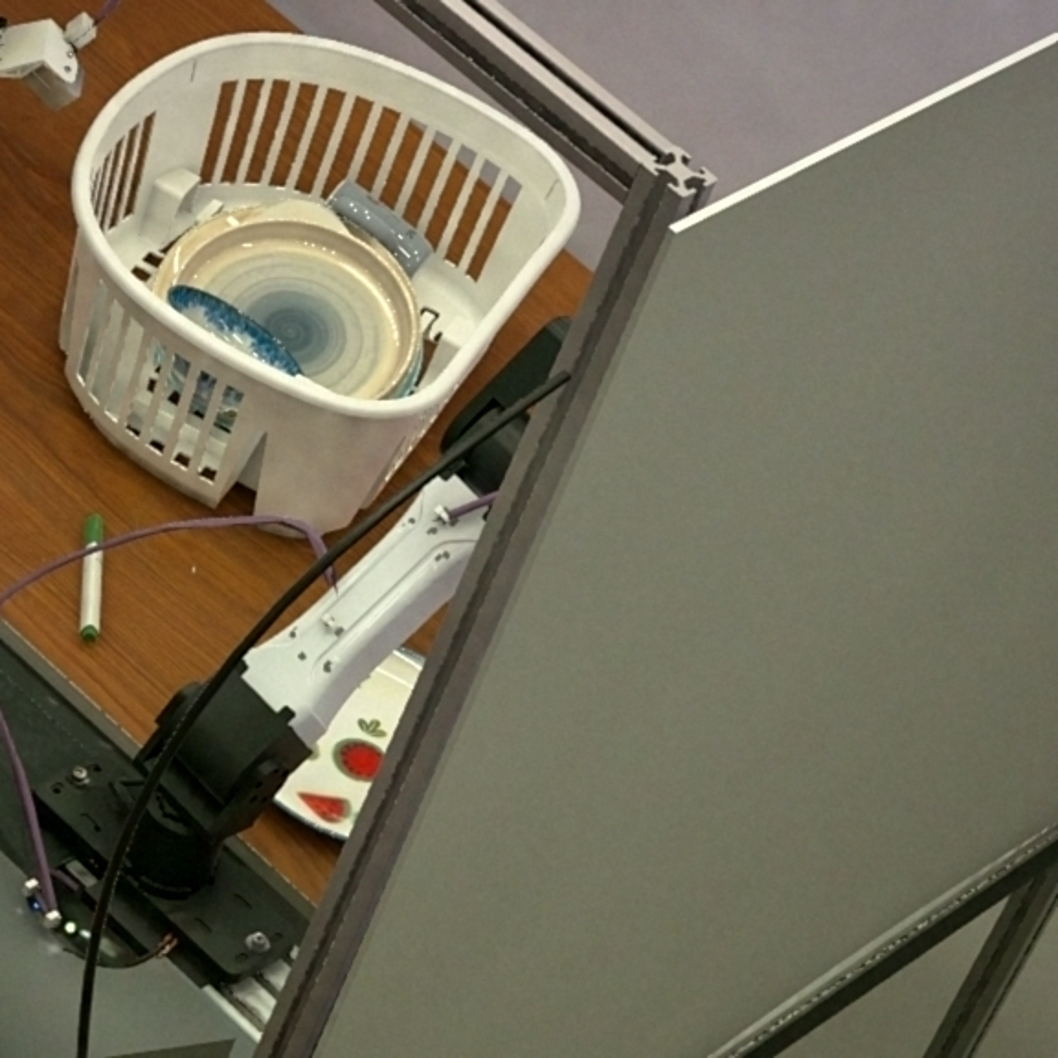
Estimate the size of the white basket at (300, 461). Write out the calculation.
True span ≈ 34.2 cm
Edges: (95, 121), (457, 388)
Span in pixels = √((457 − 95)² + (388 − 121)²) = 450 px
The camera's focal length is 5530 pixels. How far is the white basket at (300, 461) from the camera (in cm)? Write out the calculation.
Depth = focal length × true span ÷ span in pixels = 5530 × 34.2 ÷ 450 = 420.3 cm
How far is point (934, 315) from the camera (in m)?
3.153
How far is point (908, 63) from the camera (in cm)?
406.3
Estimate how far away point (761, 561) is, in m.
3.208
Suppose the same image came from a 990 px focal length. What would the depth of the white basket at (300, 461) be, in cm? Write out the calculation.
Depth = focal length × true span ÷ span in pixels = 990 × 34.2 ÷ 450 = 75.2 cm
